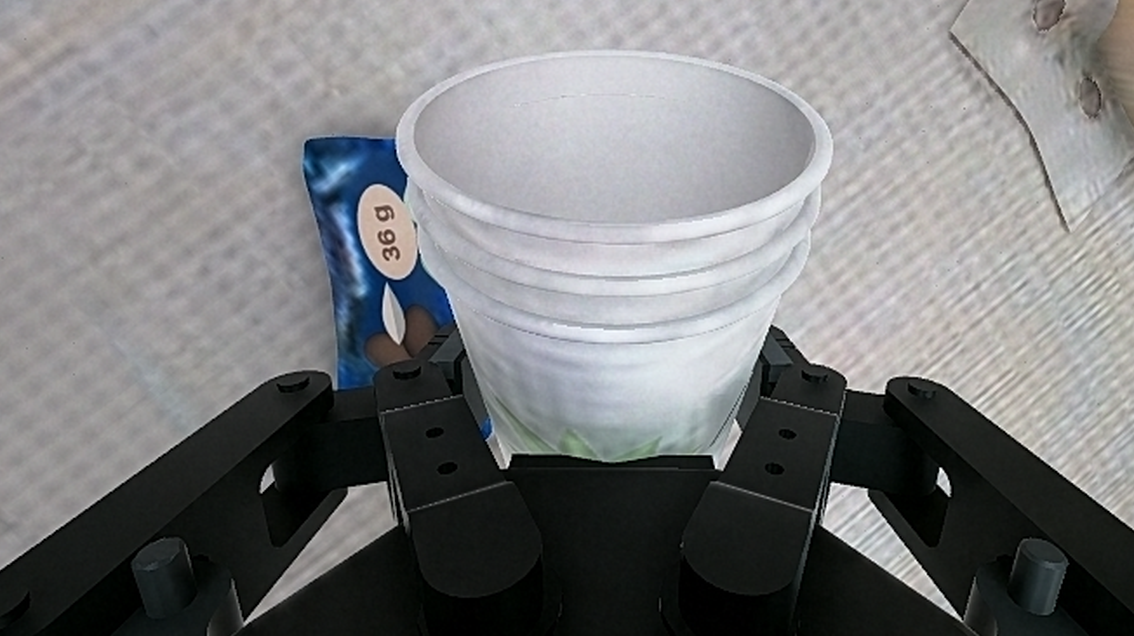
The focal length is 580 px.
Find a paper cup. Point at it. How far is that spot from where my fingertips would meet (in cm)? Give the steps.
Where the fingertips would meet: pixel (613, 339), depth ≈ 15.5 cm
Paper cup: pixel (743, 165), depth ≈ 11.8 cm
Forward = object depth − fingertip depth = 11.8 − 15.5 = -3.7 cm
Right of the fingertips ≈ 2.7 cm
Down from the fingertips ≈ -3.9 cm
Total distance = √(forward² + right² + down²) = √((-3.7)² + 2.7² + (-3.9)²) = 6.0 cm
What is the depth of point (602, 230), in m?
0.067
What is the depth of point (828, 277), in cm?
26.0
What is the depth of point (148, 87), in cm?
20.0
